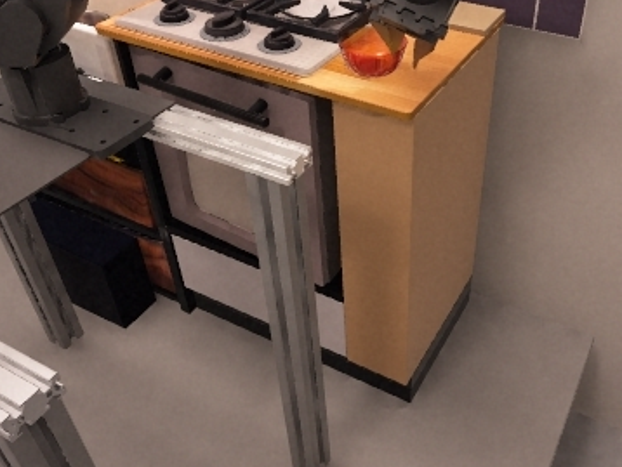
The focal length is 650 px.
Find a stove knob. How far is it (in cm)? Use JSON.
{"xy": [219, 26], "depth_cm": 78.6}
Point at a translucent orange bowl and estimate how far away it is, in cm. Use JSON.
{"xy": [370, 49], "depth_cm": 75.7}
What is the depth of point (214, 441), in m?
0.947
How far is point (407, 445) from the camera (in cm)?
94.4
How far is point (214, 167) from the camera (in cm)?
90.8
